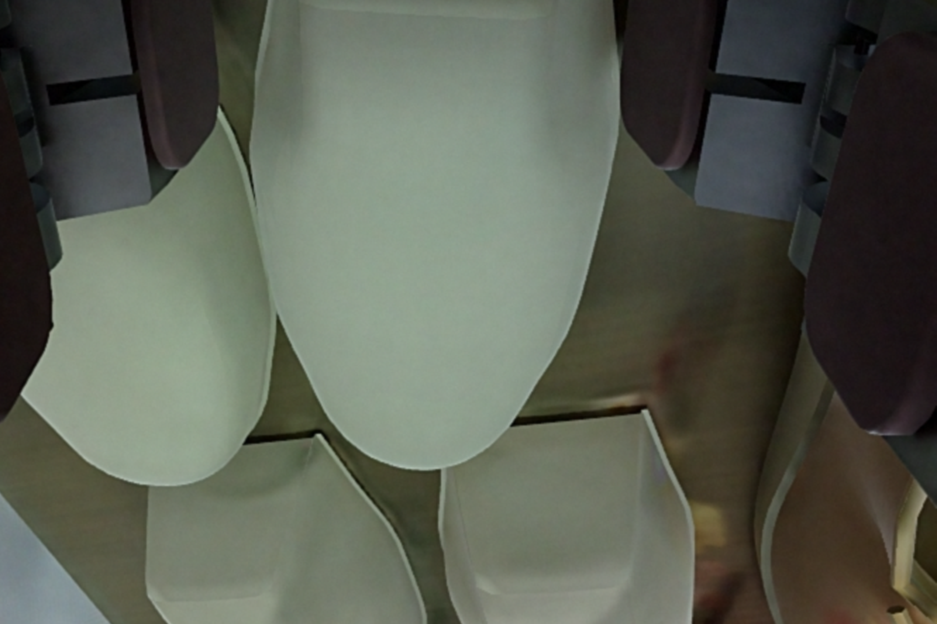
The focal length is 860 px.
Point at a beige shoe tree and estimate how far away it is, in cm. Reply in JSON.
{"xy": [509, 92], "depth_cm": 13.1}
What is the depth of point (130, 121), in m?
0.112
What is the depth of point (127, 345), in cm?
18.8
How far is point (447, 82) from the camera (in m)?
0.131
